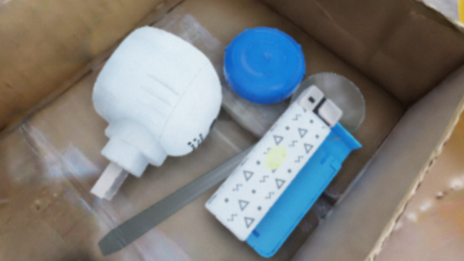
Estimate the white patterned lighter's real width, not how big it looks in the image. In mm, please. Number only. 23
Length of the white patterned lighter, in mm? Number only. 81
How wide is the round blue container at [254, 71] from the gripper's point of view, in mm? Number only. 48
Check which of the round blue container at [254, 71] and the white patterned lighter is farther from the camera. round blue container
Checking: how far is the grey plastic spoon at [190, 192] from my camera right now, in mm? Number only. 170
